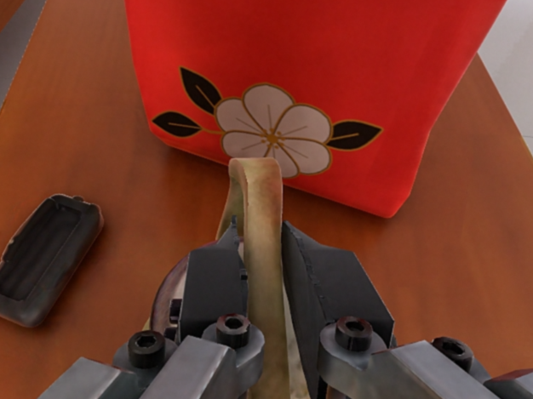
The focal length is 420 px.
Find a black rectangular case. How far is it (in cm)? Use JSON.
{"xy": [32, 259], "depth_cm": 33.5}
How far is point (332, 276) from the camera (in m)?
0.084
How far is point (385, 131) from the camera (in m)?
0.297
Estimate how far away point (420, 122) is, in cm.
28.3
